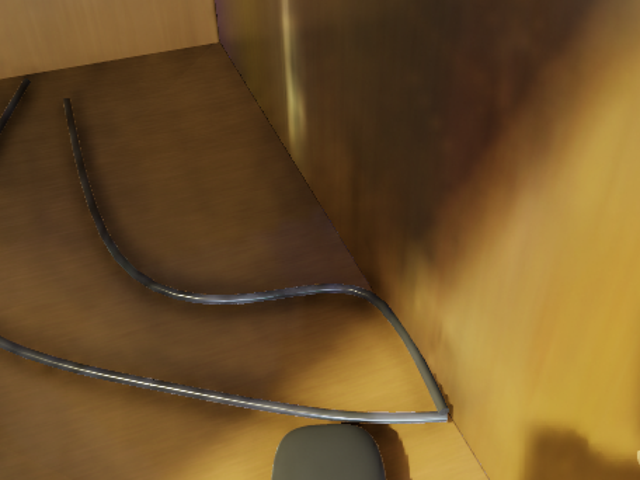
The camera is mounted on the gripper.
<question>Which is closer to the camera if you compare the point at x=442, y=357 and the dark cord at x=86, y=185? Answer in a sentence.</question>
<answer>In this photo, of the point at x=442, y=357 and the dark cord at x=86, y=185, the one closer to the camera is the point at x=442, y=357.</answer>
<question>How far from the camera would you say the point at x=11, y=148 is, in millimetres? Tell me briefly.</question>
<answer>The point at x=11, y=148 is at a depth of 351 mm.</answer>
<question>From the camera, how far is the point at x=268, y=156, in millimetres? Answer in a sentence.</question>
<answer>Along the camera's viewing axis, the point at x=268, y=156 is 345 mm out.</answer>
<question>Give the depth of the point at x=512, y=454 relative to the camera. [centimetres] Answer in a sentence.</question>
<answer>From the lens, the point at x=512, y=454 is about 20.1 cm away.</answer>
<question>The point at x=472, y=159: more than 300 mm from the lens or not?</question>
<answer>No.</answer>
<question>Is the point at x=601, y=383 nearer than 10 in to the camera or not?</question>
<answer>Yes.</answer>
